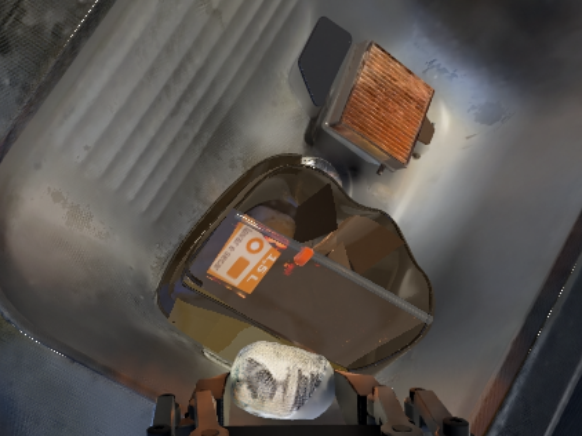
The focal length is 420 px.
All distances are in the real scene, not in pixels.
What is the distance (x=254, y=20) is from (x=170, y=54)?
0.12 meters

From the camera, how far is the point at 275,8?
0.45m

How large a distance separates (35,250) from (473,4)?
0.51m

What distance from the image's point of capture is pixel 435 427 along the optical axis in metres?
0.12

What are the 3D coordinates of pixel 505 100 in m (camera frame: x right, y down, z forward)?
(0.254, -0.140, 0.539)

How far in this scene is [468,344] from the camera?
0.39 m

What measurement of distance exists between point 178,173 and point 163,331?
0.530 ft

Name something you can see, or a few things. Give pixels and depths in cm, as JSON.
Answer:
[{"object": "orange pleated filter", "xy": [395, 102], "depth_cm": 50.8}, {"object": "brown translucent container", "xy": [364, 282], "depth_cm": 35.9}]

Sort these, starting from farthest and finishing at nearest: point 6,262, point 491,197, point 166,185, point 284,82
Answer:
point 284,82 → point 491,197 → point 166,185 → point 6,262

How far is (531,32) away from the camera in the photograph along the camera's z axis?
0.49 meters

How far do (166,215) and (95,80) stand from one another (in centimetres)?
16.8

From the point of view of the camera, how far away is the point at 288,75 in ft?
1.72

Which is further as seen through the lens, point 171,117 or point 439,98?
point 439,98

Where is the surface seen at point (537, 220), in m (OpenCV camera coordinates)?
(0.227, 0.003, 0.417)

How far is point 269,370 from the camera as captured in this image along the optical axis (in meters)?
0.20

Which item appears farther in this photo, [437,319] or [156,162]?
[437,319]

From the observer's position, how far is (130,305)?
0.40 metres

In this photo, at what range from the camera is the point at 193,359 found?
39.2 centimetres
